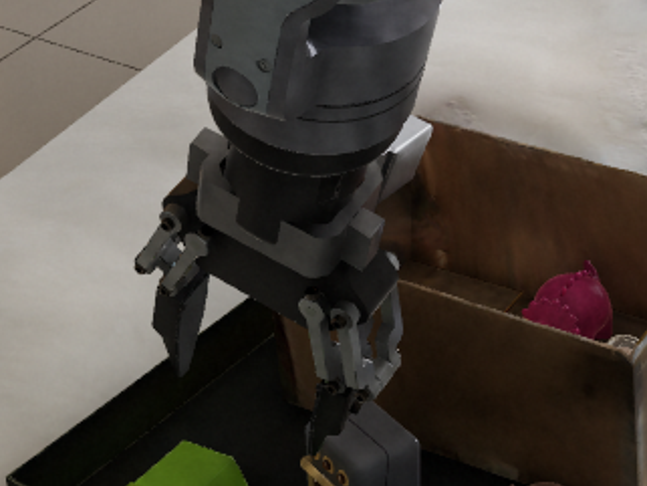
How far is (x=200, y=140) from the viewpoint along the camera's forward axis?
64.9 cm

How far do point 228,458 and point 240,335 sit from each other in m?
0.144

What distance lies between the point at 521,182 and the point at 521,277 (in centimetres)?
5.9

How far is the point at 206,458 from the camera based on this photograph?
0.784 m

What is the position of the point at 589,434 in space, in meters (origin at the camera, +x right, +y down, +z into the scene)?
(0.119, 0.086, 0.797)

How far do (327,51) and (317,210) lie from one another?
94mm

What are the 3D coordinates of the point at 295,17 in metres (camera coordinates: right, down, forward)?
(-0.008, -0.065, 0.509)

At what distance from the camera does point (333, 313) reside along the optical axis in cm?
65.2

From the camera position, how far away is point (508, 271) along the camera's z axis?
0.960 meters

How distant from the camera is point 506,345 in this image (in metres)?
0.797

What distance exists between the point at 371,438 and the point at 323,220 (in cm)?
19.5

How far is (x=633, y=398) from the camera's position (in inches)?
30.49

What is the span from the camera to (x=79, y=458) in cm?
83.6

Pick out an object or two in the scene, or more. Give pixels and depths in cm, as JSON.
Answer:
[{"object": "green hexagonal container", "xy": [206, 470], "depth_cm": 77.6}]

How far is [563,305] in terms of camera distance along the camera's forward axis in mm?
891
